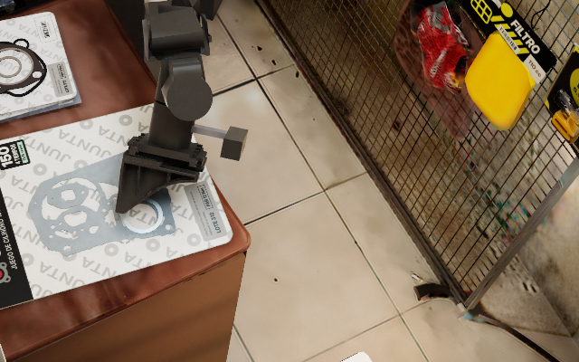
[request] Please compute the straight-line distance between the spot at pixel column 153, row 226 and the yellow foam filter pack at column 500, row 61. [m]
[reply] 0.80 m
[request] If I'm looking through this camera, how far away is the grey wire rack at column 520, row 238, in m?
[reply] 2.19 m
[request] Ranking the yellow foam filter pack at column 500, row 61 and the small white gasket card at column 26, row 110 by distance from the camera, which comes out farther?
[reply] the yellow foam filter pack
